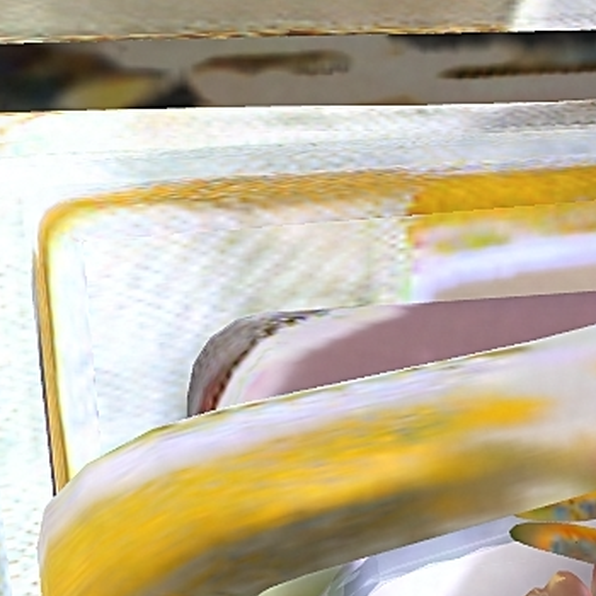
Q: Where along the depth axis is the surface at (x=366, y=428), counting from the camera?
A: 5.5 inches.
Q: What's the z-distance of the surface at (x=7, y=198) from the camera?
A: 9.4 inches.
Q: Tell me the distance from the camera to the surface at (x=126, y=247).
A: 8.1 inches.
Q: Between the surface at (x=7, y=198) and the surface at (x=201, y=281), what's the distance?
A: 2.3 inches.
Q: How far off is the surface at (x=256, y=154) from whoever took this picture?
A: 10.2 inches.
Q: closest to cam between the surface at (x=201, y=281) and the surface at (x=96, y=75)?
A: The surface at (x=201, y=281).
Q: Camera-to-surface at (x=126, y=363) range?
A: 8.4 inches.
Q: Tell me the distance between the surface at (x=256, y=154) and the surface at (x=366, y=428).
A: 5.3 inches.
